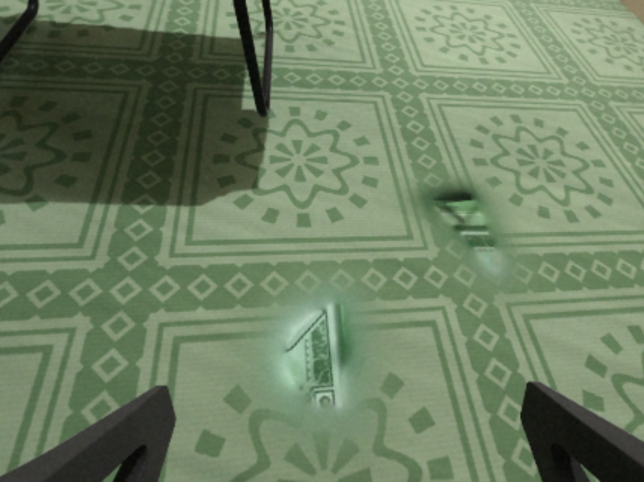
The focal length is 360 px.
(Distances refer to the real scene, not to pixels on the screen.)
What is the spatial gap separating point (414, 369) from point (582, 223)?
377 millimetres

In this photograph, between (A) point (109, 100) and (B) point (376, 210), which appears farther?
(A) point (109, 100)

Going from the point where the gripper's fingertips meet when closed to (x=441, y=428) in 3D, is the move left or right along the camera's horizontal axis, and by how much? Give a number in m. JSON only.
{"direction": "right", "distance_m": 0.118}

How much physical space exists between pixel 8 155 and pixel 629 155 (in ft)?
3.314

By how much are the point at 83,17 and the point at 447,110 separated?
71.1cm

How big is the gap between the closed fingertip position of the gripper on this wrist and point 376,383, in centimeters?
31.6

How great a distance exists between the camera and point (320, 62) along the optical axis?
2.333 ft

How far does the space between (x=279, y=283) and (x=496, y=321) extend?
0.901 feet

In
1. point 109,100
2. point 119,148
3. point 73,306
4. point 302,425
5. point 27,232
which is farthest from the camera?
point 109,100

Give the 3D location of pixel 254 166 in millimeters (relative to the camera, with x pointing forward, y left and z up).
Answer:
(546, 101, 111)

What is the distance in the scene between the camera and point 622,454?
64 mm

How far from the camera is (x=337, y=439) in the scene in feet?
1.187

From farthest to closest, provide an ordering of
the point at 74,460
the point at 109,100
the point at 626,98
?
the point at 626,98, the point at 109,100, the point at 74,460

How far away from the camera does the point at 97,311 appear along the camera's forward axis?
40.8cm

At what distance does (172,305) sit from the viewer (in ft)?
1.377

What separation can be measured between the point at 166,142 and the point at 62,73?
0.241 metres

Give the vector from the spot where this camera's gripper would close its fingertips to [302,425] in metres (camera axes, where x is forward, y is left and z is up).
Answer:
(0.262, 0.026, -0.140)

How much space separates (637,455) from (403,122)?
24.92 inches

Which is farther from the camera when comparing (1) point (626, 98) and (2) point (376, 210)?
(1) point (626, 98)

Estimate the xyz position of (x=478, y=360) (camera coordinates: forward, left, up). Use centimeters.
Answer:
(41.9, -18.4, -14.0)

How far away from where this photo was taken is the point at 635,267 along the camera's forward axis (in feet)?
1.694

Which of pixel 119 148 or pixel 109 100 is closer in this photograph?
pixel 119 148

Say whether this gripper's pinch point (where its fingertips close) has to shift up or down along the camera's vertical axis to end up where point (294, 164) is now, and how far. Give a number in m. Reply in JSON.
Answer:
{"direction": "up", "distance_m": 0.161}

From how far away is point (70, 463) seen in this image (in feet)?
0.226

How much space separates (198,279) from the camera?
440 mm

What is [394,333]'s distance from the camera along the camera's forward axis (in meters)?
0.427

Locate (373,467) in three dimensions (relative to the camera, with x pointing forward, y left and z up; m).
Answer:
(0.351, -0.050, -0.220)
